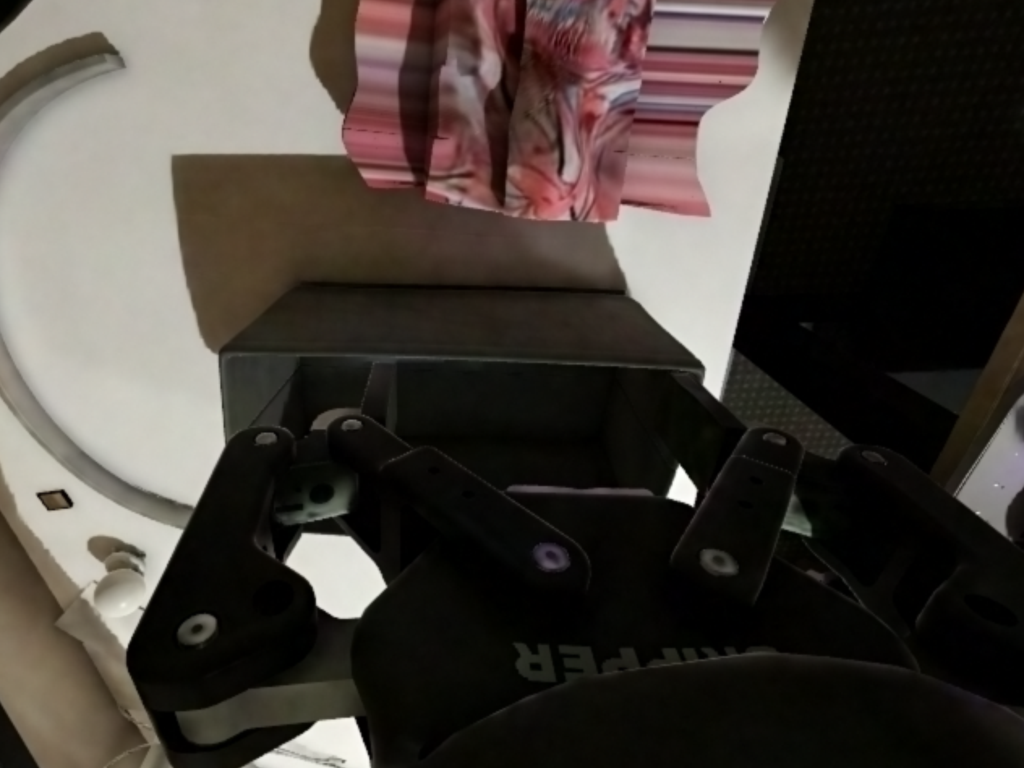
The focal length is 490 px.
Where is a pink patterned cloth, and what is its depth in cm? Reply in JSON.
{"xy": [485, 59], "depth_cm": 23.6}
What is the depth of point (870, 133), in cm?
102.4
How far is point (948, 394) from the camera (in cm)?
107.2
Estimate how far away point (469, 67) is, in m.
0.237
